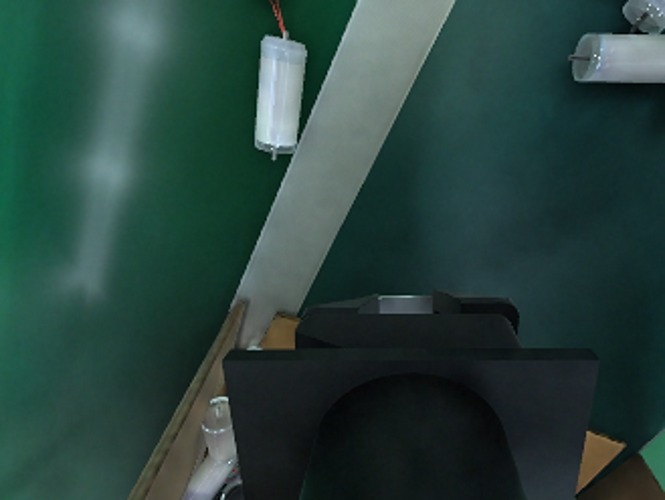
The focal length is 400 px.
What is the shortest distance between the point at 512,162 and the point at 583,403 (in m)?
0.143

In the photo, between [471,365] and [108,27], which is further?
[108,27]

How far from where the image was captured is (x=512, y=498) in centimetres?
7.8

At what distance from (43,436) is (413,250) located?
1.085 feet

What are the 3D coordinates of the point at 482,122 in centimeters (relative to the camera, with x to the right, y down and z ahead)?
(8.0, -6.7, 20.3)

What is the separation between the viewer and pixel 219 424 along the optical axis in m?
0.255

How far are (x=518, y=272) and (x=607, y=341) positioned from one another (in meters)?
0.088

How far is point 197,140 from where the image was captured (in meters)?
0.235

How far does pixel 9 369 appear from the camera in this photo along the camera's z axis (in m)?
0.332

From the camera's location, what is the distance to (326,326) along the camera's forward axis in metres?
0.132

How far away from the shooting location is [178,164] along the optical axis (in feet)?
0.797

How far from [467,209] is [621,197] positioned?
8.9 centimetres

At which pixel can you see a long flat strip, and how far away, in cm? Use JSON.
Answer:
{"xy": [411, 21], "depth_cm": 18.8}

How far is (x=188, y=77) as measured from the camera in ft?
0.725

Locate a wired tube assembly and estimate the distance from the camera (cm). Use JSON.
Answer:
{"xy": [271, 118], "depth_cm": 20.2}

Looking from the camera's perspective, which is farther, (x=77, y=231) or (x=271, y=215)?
(x=77, y=231)

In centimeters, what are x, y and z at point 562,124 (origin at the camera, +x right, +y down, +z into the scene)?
(12.3, -6.7, 19.7)

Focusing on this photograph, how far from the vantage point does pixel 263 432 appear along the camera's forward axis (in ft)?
0.399

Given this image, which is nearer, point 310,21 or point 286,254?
point 310,21
